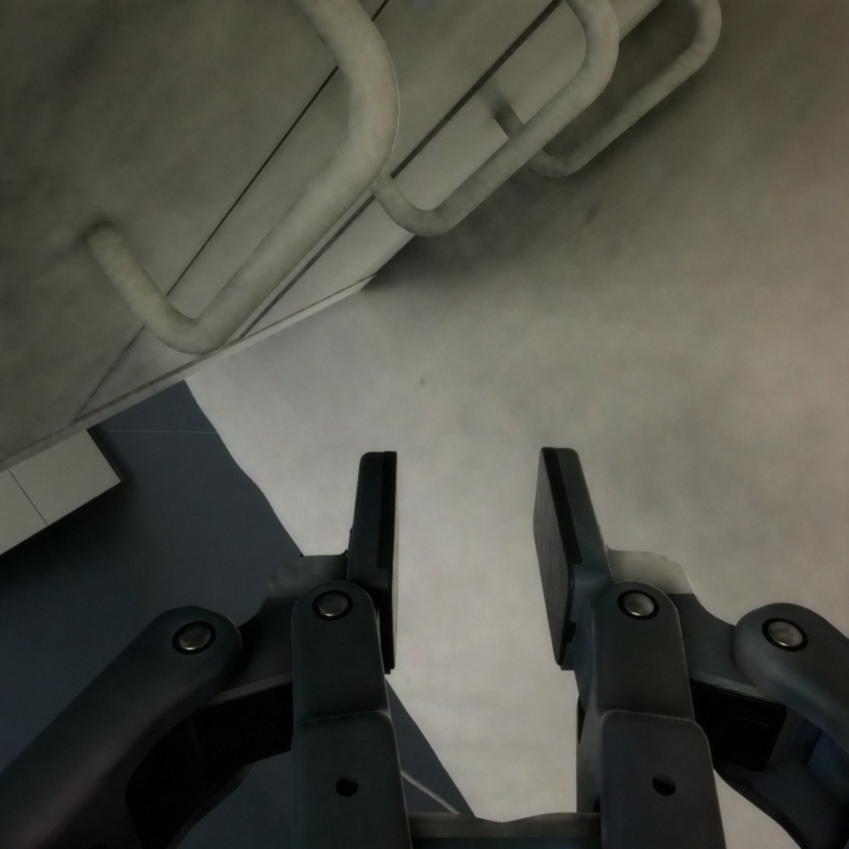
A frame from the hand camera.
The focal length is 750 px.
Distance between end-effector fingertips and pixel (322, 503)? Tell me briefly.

Close to 13.2 inches.

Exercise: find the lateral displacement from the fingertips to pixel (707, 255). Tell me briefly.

3.9 inches to the right to line up with pixel (707, 255).

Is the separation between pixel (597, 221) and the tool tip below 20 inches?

yes

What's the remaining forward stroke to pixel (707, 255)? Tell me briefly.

6.1 inches in the pointing direction.

